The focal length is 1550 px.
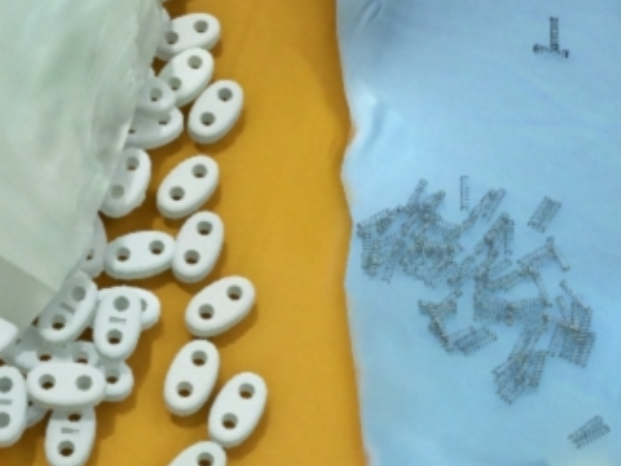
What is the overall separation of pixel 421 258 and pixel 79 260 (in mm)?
101

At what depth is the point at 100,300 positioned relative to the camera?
443mm

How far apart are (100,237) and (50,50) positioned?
56mm

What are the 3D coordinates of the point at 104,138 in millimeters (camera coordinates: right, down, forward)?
(-60, -28, 450)

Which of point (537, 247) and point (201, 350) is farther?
point (537, 247)

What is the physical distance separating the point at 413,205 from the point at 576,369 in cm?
6.8

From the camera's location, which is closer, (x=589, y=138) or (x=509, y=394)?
(x=509, y=394)

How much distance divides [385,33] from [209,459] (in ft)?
0.494

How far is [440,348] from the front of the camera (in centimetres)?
45.1

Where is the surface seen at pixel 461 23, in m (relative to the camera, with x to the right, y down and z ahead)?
(0.048, -0.067, 0.501)

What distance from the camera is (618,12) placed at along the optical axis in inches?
20.04

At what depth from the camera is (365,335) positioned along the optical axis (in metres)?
0.450

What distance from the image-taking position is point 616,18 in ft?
1.667

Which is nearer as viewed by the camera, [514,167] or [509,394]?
[509,394]

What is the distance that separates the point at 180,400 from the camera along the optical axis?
1.420 ft

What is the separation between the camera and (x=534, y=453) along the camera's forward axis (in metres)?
0.440

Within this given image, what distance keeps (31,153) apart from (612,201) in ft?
0.578

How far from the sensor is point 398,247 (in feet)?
1.512

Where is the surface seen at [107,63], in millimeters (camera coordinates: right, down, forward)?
(-59, -49, 449)

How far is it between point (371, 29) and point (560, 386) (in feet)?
0.417

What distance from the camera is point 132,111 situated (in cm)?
45.3
